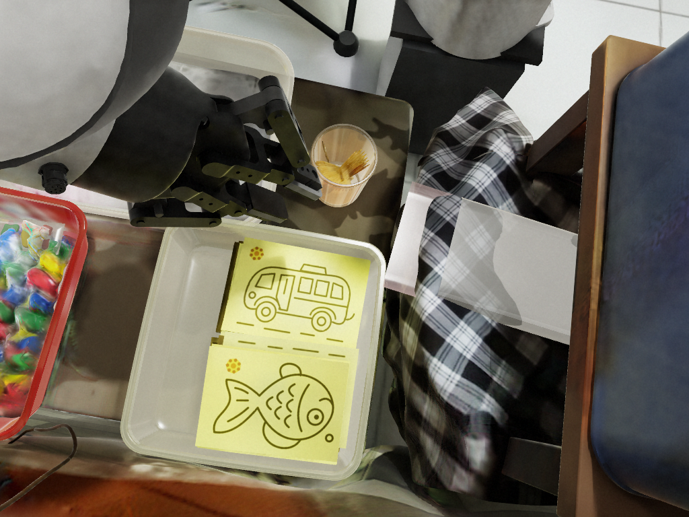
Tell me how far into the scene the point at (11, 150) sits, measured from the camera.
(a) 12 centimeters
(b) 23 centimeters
a
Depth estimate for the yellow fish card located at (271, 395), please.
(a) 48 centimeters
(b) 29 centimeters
a
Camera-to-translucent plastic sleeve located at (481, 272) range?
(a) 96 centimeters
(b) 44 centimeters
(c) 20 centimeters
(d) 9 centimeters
b
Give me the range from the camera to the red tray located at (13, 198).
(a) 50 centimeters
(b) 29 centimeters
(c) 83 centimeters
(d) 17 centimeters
a
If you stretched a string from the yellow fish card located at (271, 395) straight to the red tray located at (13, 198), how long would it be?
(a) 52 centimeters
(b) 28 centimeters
b
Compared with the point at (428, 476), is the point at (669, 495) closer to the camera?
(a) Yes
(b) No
a
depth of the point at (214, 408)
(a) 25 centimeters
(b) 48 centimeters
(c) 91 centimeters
b
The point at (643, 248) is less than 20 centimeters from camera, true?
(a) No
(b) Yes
a
